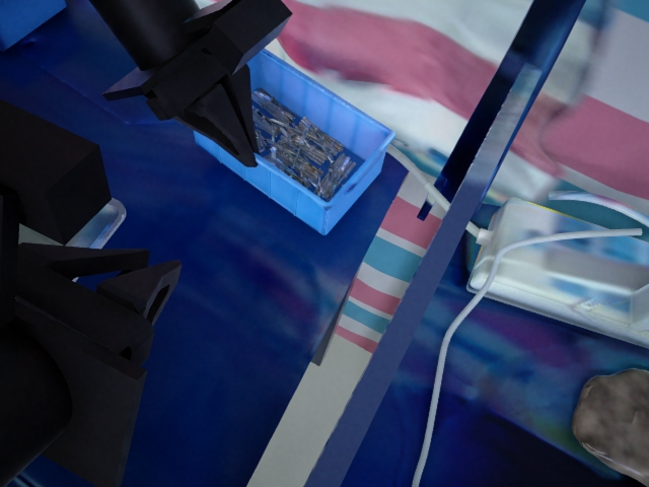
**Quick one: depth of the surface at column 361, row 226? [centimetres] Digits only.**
46.4

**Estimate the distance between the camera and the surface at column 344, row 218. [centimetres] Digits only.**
46.6

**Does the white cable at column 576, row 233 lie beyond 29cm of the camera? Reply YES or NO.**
YES

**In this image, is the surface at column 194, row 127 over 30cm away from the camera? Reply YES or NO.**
YES

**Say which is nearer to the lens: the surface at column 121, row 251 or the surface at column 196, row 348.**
surface at column 121, row 251

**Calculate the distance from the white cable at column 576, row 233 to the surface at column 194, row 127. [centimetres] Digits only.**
29.2

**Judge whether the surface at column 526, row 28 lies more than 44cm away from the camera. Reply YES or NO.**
NO

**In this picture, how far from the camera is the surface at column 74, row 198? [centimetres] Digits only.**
15.1

